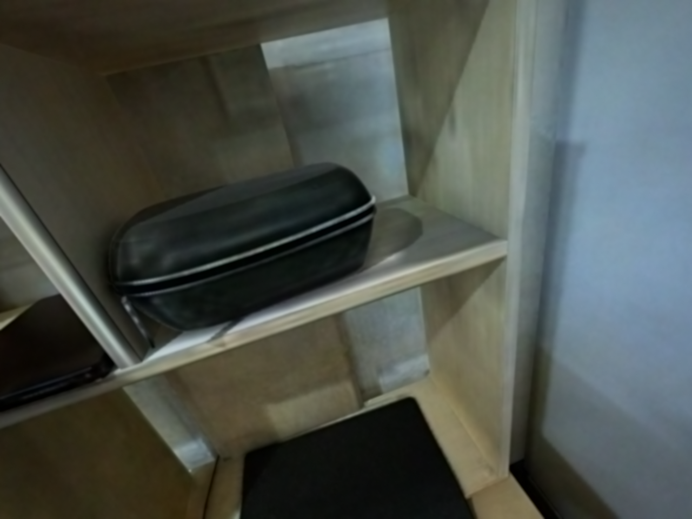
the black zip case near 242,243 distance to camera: 25 cm.
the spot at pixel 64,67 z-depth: 29 cm.
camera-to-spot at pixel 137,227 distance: 25 cm.
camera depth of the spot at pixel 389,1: 35 cm.
